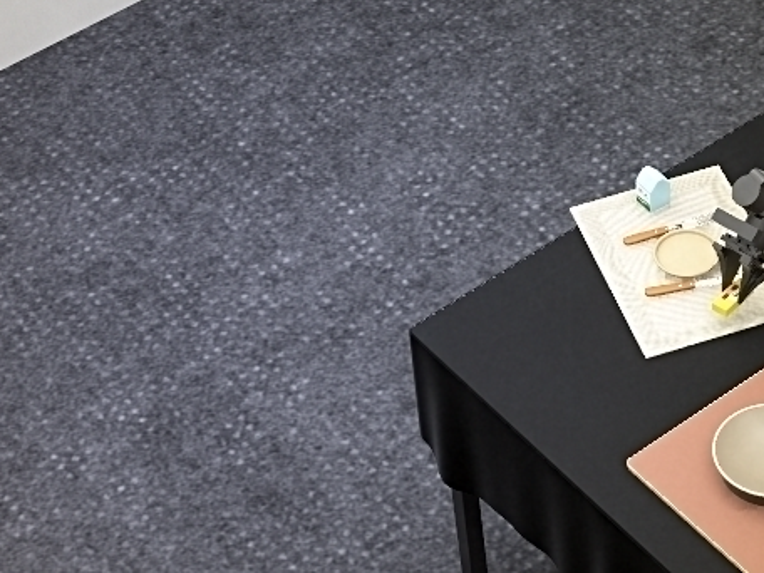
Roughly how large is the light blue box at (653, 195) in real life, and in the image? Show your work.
Actual span ~ 8.1 cm
Edge pixels: (653, 169), (653, 210)
Apparent span = 210 - 169 = 41 px
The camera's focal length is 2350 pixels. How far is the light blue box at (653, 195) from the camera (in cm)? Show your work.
Depth = focal length * actual span / apparent span = 2350 * 8.1 / 41 = 464.3 cm
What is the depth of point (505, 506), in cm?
431.5
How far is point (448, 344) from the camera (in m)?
4.282
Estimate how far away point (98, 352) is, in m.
5.366
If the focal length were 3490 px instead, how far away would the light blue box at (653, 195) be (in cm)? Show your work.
Depth = focal length * actual span / apparent span = 3490 * 8.1 / 41 = 689.5 cm
